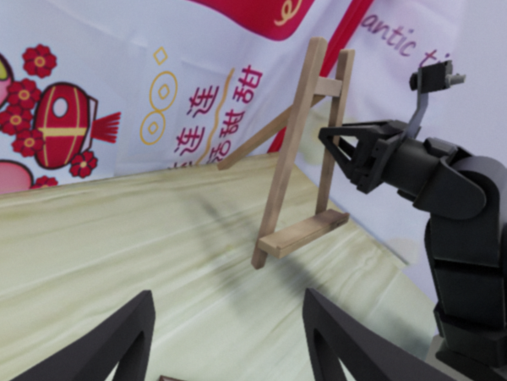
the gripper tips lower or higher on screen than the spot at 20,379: higher
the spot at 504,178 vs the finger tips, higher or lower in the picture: higher
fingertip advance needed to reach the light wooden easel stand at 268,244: 0.20 metres
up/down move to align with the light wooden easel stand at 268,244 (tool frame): down 0.10 metres
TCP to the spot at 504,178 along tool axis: 0.18 metres
